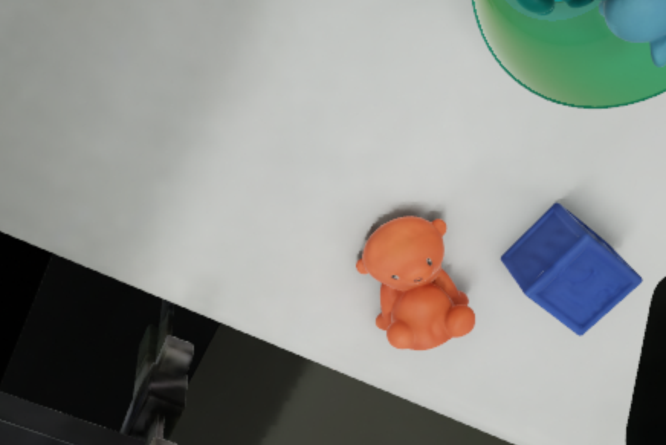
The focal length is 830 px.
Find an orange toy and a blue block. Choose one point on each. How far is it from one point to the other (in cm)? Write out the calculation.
Orange toy: pixel (413, 274), depth: about 52.9 cm
Blue block: pixel (582, 279), depth: about 52.1 cm
Offset across the image: about 10.5 cm
Depth offset = 52.9 - 52.1 = 0.8 cm
Straight-line distance = sqrt(offset across the image^2 + depth offset^2) = sqrt(10.5^2 + 0.8^2) = 10.5 cm
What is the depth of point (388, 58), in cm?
50.9
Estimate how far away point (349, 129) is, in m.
0.53
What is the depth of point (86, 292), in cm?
103.2
